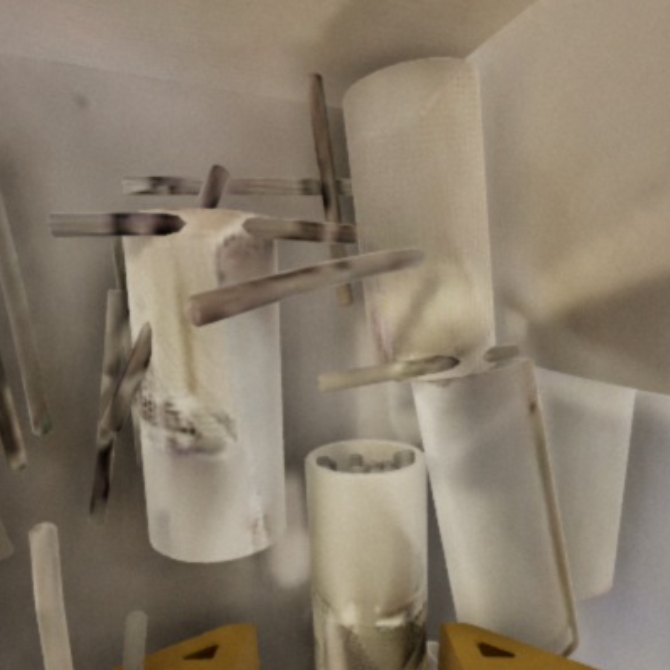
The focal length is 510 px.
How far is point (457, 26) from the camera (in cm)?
6.1
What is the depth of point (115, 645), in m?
0.087
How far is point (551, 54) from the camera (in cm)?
7.5
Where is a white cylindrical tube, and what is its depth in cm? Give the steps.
Pixel: (371, 655)
Endpoints: (311, 594), (427, 591)
Size in pixels = √((427 − 311)² + (594 − 591)²) = 116 px
Actual size ≈ 2.0 cm
Depth = focal length × actual size / size in pixels = 510 × 2.0 / 116 = 8.8 cm
